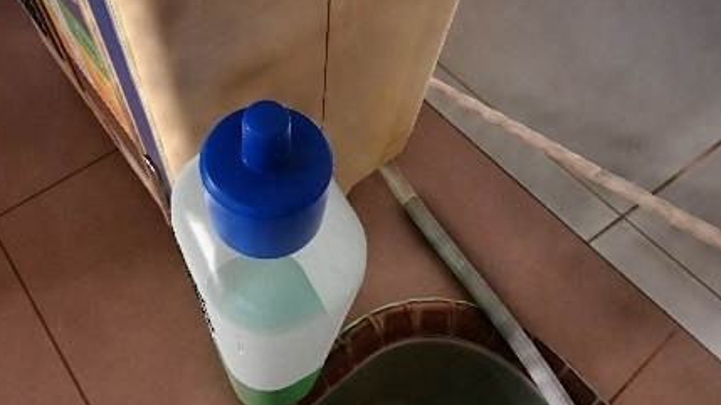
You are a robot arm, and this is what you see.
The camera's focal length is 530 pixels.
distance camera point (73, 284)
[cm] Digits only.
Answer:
28.9
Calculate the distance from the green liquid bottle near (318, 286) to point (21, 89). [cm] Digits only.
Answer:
33.0
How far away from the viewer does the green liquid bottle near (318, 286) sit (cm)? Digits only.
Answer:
12.8
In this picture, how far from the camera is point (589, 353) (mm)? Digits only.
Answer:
323
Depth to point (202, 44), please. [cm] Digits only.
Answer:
12.8
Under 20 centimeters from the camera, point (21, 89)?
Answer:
No
